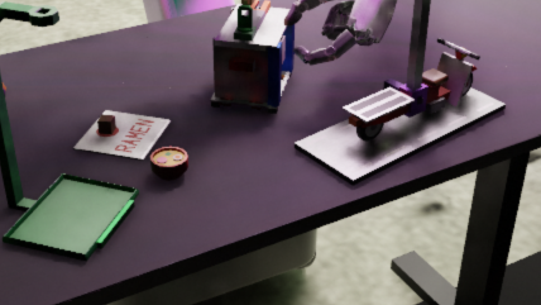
Answer this for the image: the bent bar at (417, 34) closer to the camera than the spot at pixel (486, 233)? Return a boolean.
Answer: True
Answer this for the image: the green tray at (80, 208) closer to the camera than the spot at pixel (489, 38)? Return a boolean.
Answer: True
Answer this for the image: the spot at pixel (513, 239) closer to the camera than the white ramen panel at (135, 143)? Return a boolean.
Answer: False
Answer this for the image: the spot at pixel (443, 136) closer to the camera than the spot at pixel (405, 246)? Return a boolean.
Answer: True
Answer this for the image: the spot at pixel (162, 179) closer to the camera than the spot at pixel (386, 284)? Return a boolean.
Answer: True
Checking: how far is the white ramen panel at (135, 143) from the spot at pixel (405, 246)? Roughly is fine.
Answer: 1.2 m.
What's the as-the-crow-flies distance from the green tray at (80, 208) to the bent bar at (417, 34)? Roughly is fine.
Answer: 0.5 m.
